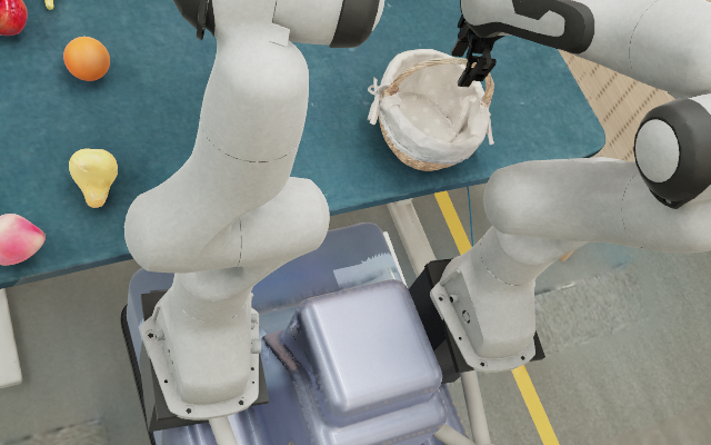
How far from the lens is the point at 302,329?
136.6 centimetres

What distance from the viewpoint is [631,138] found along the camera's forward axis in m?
2.151

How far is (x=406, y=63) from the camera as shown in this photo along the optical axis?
5.191 feet

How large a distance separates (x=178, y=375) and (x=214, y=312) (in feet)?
0.470

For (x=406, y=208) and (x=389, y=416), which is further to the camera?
(x=406, y=208)

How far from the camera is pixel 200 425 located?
5.207 feet

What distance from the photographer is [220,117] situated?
2.726 feet

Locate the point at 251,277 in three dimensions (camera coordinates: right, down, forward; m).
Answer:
(-0.136, 0.072, 1.086)

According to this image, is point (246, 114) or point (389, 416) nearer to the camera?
point (246, 114)

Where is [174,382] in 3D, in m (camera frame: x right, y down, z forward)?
(-0.273, 0.241, 1.258)

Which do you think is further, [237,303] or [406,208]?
[406,208]

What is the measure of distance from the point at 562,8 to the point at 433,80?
63.2 centimetres

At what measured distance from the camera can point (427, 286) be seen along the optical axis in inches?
60.31

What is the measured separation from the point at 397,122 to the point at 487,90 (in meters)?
0.183

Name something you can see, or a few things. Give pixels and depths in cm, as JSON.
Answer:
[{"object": "orange", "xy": [92, 53], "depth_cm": 144.1}, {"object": "basket", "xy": [441, 137], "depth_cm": 163.7}, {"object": "yellow fruit", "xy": [92, 181], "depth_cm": 134.4}]

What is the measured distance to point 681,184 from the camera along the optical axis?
0.864m

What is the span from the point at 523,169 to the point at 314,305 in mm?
423

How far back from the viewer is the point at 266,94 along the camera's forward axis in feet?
2.623
